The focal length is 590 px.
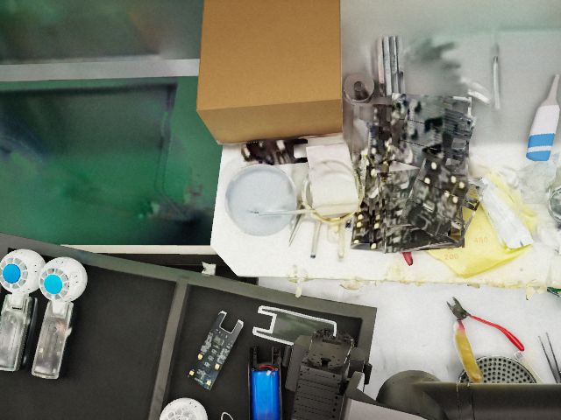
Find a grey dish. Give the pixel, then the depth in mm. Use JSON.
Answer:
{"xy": [275, 184], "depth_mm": 861}

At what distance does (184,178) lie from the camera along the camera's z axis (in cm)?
97.7

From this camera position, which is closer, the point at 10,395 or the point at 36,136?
the point at 10,395

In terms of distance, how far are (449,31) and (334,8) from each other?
0.225 m

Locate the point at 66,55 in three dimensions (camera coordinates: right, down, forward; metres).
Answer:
(-0.383, -0.276, 1.050)

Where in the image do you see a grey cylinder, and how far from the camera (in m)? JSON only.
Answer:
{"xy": [358, 81], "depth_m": 0.861}

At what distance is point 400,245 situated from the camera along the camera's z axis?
80.3 centimetres

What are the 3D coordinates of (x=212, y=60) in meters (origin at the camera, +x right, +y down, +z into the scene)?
(-0.088, -0.193, 0.761)

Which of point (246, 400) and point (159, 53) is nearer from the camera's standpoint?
point (246, 400)

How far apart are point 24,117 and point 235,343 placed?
559mm

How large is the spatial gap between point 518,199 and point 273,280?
0.380 meters

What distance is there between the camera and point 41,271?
2.733ft

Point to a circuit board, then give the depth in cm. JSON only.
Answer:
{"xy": [401, 179], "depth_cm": 81.3}

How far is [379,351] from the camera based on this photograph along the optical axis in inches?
34.76

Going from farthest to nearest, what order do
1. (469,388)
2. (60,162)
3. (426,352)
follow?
(60,162) → (426,352) → (469,388)

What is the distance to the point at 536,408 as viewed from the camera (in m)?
0.490

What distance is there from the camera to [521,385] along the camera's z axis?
0.517 metres

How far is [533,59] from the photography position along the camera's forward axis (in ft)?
2.833

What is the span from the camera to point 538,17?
877mm

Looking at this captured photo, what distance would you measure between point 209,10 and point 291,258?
35.5 centimetres
